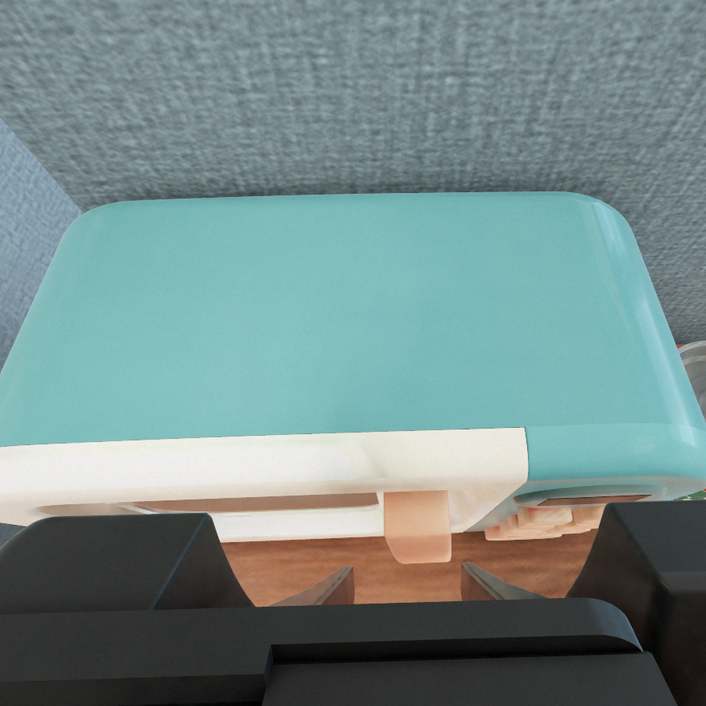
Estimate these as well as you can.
depth from camera for the spot at pixel (472, 373)
A. 19.6 centimetres B. 12.5 centimetres

B.

What's the camera depth reading for the spot at pixel (275, 217)?
A. 15.5 centimetres B. 26.5 centimetres C. 45.3 centimetres D. 9.0 centimetres

A.

What's the distance from my viewpoint to the spot at pixel (214, 224)?
A. 15.6 centimetres B. 10.7 centimetres C. 22.7 centimetres

A.

